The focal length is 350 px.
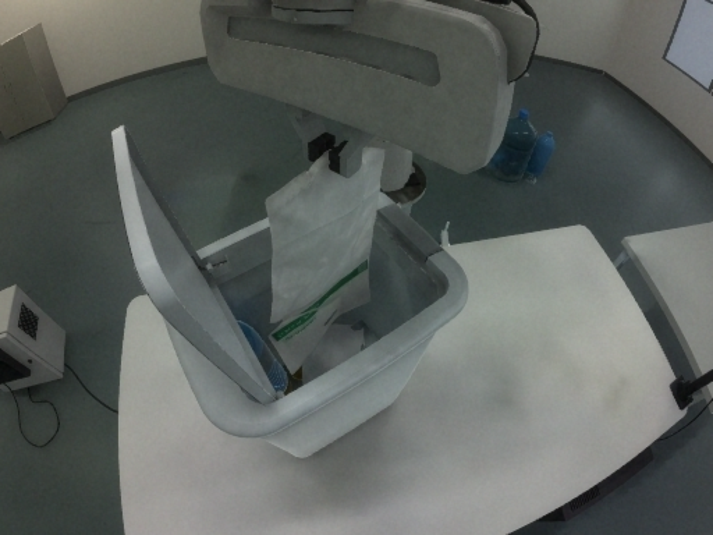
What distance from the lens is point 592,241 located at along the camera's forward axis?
82.4 cm

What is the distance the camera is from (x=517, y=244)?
0.80 meters

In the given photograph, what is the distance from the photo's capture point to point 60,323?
1367 millimetres

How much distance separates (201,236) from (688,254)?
7.227 feet

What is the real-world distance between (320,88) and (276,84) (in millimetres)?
35

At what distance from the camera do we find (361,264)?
355 millimetres

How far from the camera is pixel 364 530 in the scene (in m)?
0.43

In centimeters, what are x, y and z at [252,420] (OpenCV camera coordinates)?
(-7.3, 10.7, 22.3)

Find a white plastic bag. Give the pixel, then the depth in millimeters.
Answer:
(319, 258), 267 millimeters

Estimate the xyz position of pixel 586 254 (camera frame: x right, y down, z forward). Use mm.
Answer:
(613, -35, 794)

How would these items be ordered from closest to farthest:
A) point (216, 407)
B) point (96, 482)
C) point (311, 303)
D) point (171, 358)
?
point (216, 407) < point (311, 303) < point (171, 358) < point (96, 482)

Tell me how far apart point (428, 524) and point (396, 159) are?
0.77 m

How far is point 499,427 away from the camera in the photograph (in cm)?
53.6

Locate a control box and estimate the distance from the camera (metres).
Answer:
(20, 316), 0.965 metres

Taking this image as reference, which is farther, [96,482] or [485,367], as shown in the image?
[96,482]

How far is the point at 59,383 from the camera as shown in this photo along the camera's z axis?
3.870ft

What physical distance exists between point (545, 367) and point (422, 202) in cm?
149.0

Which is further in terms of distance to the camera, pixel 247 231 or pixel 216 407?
pixel 247 231

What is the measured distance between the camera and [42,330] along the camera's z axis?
1.11 meters
